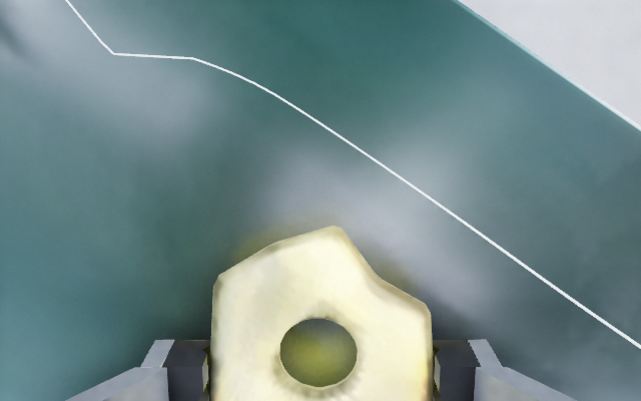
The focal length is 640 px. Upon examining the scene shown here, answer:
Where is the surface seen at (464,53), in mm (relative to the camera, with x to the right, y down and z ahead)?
(39, -39, 173)

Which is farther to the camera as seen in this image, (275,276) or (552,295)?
(552,295)

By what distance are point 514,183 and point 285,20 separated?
2.99 inches

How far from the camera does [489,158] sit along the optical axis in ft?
0.57

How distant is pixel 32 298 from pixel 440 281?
113 millimetres

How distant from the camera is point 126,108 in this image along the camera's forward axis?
17.5cm

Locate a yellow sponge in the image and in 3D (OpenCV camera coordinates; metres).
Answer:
(286, 297), at (-0.008, 0.023, 0.156)

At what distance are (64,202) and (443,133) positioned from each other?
105mm

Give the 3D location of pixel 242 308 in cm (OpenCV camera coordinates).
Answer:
(-1.9, 2.6, 15.6)

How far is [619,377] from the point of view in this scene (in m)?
0.18

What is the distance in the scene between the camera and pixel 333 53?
6.82 inches

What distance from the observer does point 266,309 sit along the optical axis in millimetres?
156

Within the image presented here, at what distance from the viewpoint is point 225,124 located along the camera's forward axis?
0.17 m

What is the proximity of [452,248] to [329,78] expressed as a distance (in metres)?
0.06

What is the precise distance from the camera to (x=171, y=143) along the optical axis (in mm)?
175

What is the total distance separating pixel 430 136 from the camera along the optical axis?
0.573ft

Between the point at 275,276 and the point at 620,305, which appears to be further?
the point at 620,305
